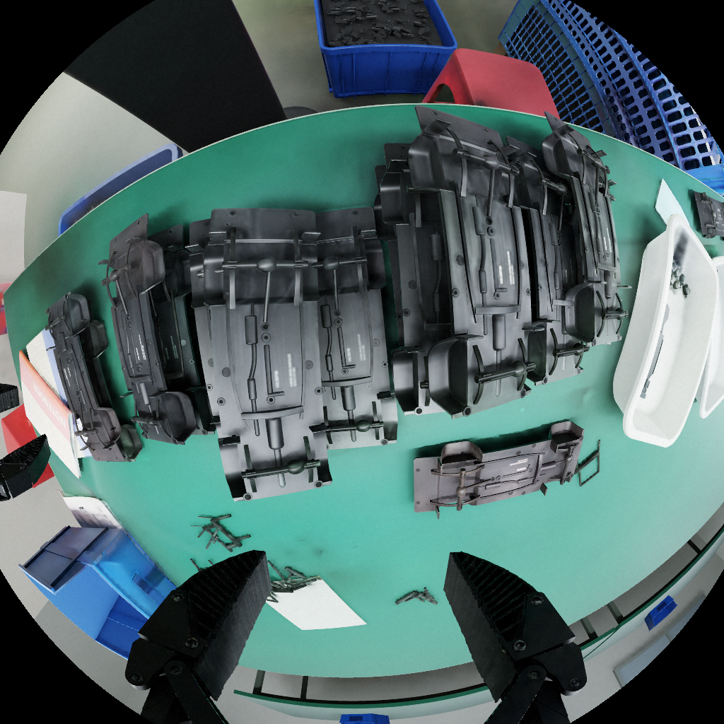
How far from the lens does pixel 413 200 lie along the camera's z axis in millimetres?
170

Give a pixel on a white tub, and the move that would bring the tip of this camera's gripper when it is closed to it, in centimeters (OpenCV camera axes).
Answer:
(679, 368), offset (45.9, -9.5, 10.8)

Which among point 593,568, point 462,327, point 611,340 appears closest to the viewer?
point 462,327

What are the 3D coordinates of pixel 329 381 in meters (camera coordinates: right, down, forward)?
(-0.026, 0.015, 0.223)

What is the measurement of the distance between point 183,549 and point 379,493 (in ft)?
1.095

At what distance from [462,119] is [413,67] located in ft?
3.031

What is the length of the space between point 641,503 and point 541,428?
0.408 meters

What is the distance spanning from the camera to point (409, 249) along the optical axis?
0.173 meters

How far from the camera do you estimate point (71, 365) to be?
0.200 m

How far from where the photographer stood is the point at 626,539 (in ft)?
1.134

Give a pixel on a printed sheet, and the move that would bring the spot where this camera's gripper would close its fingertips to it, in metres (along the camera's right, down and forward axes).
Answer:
[93, 515], offset (-0.498, 0.182, 0.189)

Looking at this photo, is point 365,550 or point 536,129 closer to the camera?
point 536,129

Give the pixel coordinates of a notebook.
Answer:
(49,410)

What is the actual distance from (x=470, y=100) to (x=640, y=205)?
0.439m

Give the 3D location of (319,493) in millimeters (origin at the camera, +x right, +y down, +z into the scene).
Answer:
(-45, 139, 281)

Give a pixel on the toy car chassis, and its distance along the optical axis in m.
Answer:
(146, 372), 0.193 m

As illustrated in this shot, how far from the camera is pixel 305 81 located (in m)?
0.729

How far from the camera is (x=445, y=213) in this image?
0.443ft

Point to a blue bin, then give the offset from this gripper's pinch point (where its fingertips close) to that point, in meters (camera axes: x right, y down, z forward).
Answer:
(124, 568), offset (-0.391, 0.239, 0.146)

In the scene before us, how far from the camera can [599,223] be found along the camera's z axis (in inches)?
6.05

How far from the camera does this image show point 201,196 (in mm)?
207

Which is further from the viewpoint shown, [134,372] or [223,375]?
[134,372]
